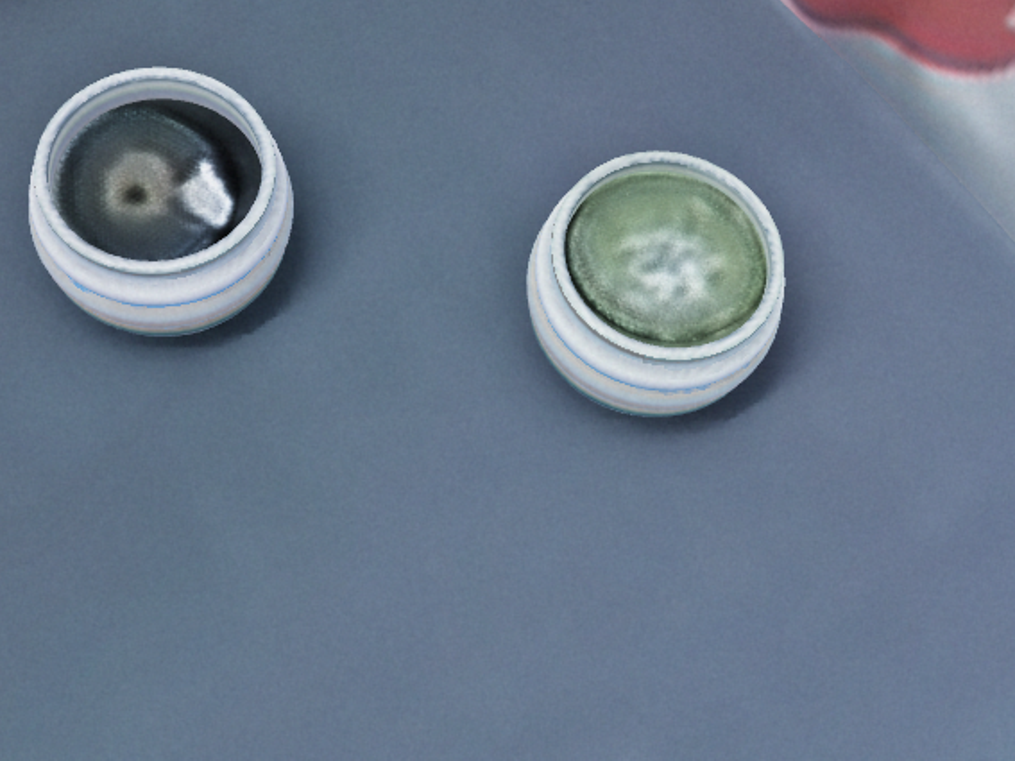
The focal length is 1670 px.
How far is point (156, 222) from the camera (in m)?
0.405
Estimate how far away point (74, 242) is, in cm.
38.9
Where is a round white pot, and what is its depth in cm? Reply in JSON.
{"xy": [151, 187], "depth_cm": 41.0}
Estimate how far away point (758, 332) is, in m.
0.403
